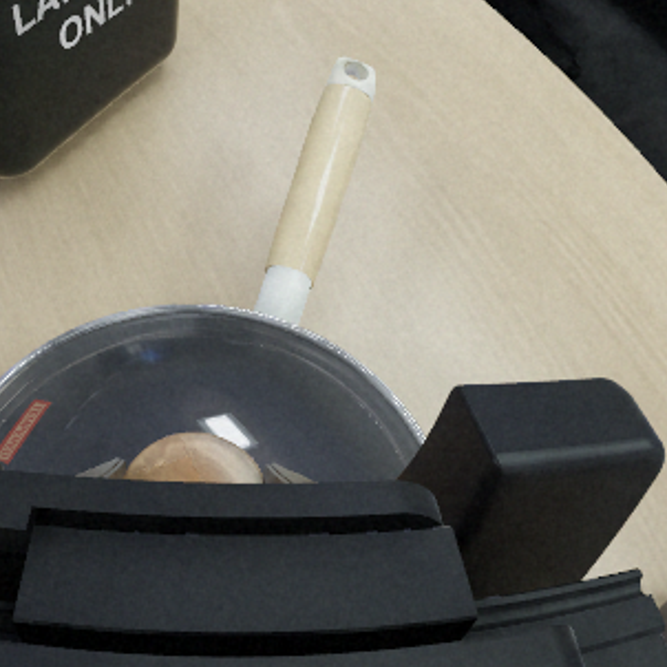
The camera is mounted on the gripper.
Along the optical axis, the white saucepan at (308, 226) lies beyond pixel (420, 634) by 8.6 inches.
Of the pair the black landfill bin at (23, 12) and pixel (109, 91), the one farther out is pixel (109, 91).
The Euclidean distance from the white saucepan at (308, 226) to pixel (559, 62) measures 70.1 inches.
